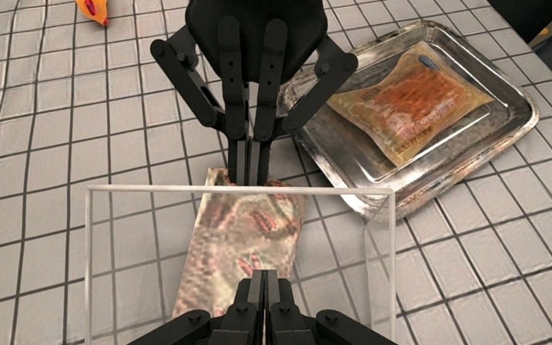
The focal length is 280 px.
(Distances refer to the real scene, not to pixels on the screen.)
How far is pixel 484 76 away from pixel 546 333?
267mm

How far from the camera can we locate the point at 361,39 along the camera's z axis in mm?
371

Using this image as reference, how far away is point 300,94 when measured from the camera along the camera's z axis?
1.038 feet

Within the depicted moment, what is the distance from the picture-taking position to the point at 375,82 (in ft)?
1.09

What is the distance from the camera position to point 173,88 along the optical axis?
32.3cm

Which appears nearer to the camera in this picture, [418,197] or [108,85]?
[418,197]

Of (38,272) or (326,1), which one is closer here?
(38,272)

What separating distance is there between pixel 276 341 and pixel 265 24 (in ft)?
0.51

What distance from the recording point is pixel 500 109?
0.32 m

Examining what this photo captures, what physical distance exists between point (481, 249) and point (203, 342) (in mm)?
264

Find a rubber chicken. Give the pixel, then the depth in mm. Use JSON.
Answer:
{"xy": [94, 3], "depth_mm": 336}

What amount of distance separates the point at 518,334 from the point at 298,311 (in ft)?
0.76

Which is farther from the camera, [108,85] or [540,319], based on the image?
[108,85]

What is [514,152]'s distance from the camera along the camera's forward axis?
0.30 metres

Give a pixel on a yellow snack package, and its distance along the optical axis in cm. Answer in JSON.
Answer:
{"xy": [421, 84], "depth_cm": 29.6}

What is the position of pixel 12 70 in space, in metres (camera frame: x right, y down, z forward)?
(-0.315, -0.121, 0.325)

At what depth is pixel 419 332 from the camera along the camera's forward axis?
22.5 cm

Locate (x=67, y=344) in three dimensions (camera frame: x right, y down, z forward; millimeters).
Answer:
(-162, 134, 210)

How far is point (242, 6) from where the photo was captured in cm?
15.7
